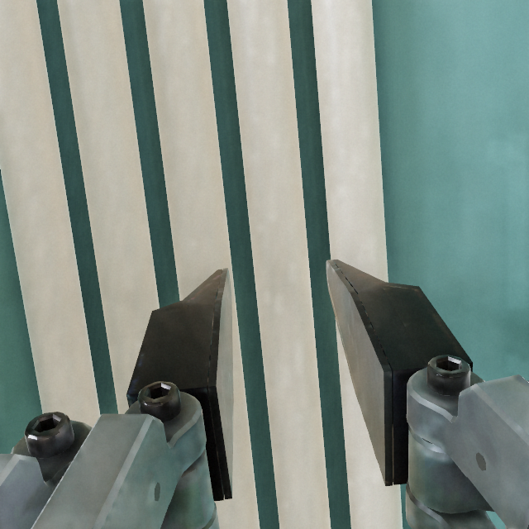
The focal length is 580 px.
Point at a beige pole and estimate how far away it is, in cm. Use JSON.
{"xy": [349, 158], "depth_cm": 15.3}
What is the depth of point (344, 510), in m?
0.191
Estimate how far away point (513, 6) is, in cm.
16.4
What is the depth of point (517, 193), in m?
0.173
